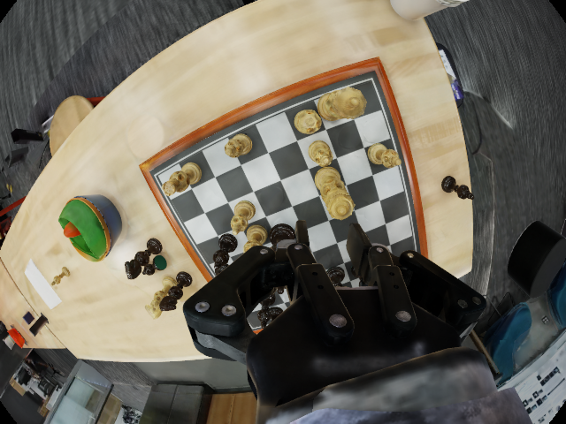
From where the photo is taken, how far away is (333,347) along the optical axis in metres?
0.067

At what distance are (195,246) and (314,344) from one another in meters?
0.313

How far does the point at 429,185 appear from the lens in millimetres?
323

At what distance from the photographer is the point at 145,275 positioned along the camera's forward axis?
0.399 metres

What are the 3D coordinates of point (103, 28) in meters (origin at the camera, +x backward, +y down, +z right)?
(-0.918, -1.277, -1.252)

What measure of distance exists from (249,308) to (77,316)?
79.9 cm

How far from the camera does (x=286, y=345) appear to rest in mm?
67

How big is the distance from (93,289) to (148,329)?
6.87 inches

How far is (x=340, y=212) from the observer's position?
0.686 ft

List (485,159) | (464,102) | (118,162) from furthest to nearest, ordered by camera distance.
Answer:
(485,159)
(464,102)
(118,162)

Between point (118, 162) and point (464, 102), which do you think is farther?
point (464, 102)

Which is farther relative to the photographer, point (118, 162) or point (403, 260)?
point (118, 162)

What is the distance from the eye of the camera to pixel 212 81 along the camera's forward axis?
27.5cm

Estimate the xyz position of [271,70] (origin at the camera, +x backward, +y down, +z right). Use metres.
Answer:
(-0.270, -0.187, -0.015)

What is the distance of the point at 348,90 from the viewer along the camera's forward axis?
16.9cm

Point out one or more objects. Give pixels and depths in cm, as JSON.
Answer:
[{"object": "light wooden chessman", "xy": [235, 148], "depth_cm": 23.7}, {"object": "bowl", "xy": [72, 214], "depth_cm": 27.5}, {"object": "white paper sheet", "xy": [45, 293], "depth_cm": 46.5}]

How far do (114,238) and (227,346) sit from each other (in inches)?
14.42

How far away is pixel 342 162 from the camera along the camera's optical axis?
29.5 cm
